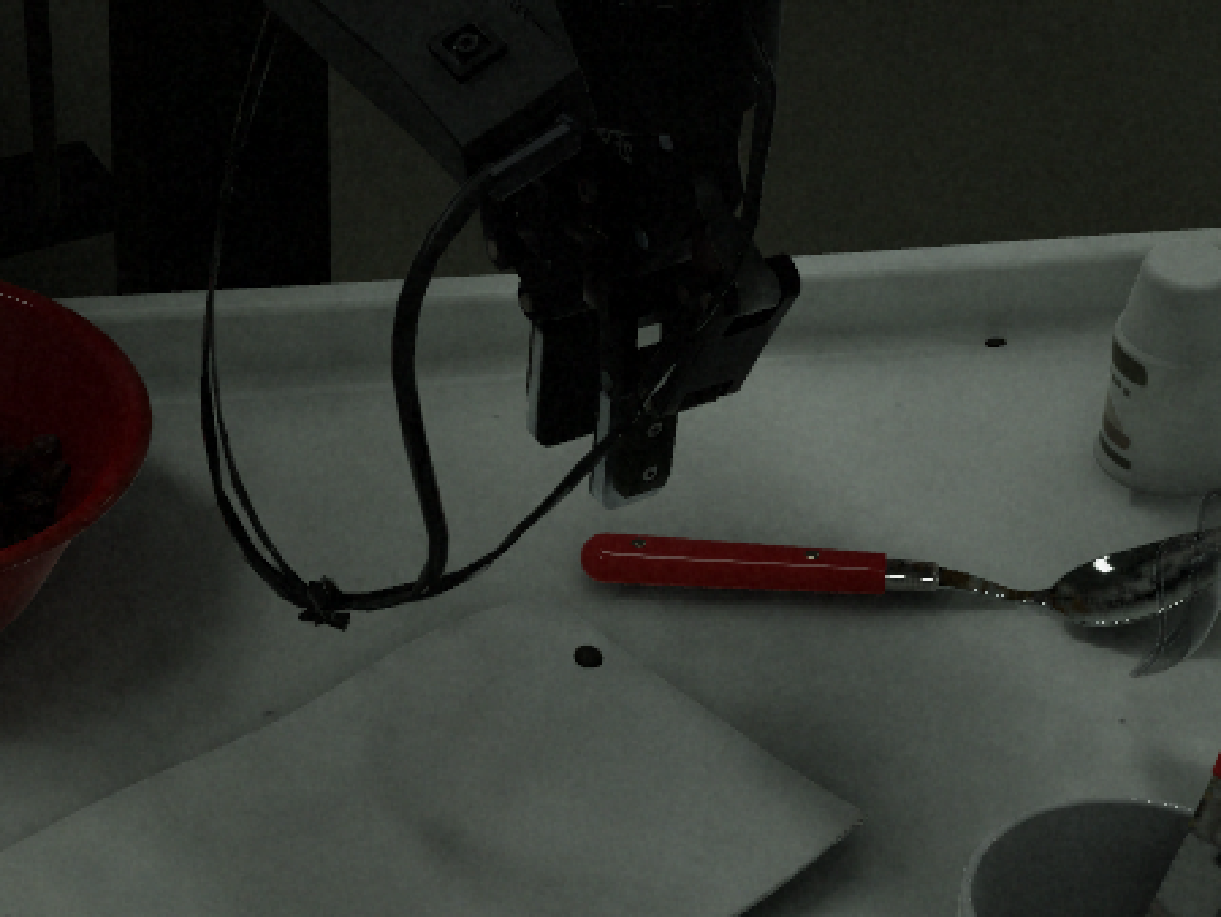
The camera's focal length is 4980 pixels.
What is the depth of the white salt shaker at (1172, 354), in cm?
146.7
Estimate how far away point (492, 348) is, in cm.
149.0
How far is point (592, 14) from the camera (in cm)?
122.4
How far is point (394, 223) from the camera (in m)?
2.898
